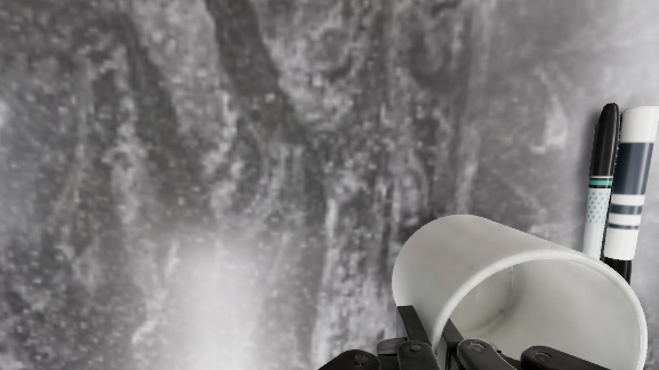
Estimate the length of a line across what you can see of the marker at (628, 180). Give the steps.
Physical span ≈ 9.3 cm
Endpoints: (615, 259), (642, 106)
Span in pixels = √((642 - 615)² + (259 - 106)²) = 155 px
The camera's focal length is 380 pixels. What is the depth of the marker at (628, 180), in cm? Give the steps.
Distance = focal length × physical span / span in pixels = 380 × 9.3 / 155 = 22.8 cm
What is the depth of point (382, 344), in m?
0.137
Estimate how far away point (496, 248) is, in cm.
14.2
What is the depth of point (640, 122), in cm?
22.7
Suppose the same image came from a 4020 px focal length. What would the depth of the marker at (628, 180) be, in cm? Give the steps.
Distance = focal length × physical span / span in pixels = 4020 × 9.3 / 155 = 241.2 cm
